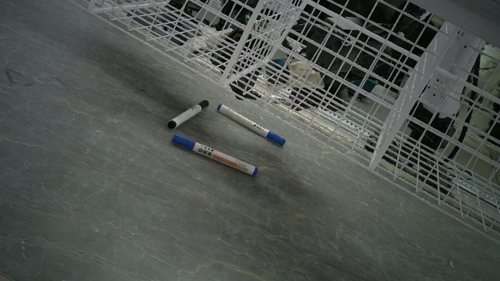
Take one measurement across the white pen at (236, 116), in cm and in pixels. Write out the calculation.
Actual size ≈ 10.3 cm
Endpoints: (218, 106), (267, 133)
Apparent size = √((267 − 218)² + (133 − 106)²) = 56 px
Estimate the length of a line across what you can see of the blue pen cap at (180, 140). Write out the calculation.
Actual size ≈ 3.4 cm
Endpoints: (173, 137), (194, 146)
Apparent size = √((194 − 173)² + (146 − 137)²) = 23 px
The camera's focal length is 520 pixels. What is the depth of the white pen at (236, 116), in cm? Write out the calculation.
Depth = focal length × actual size / apparent size = 520 × 10.3 / 56 = 95.6 cm
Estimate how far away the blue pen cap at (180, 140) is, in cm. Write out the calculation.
Depth = focal length × actual size / apparent size = 520 × 3.4 / 23 = 76.9 cm
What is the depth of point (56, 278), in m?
0.49
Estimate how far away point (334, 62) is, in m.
0.71
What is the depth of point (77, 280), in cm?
49.6
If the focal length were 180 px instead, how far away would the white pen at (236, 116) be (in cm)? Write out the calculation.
Depth = focal length × actual size / apparent size = 180 × 10.3 / 56 = 33.1 cm
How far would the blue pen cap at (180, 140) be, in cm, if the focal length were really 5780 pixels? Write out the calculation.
Depth = focal length × actual size / apparent size = 5780 × 3.4 / 23 = 854.4 cm
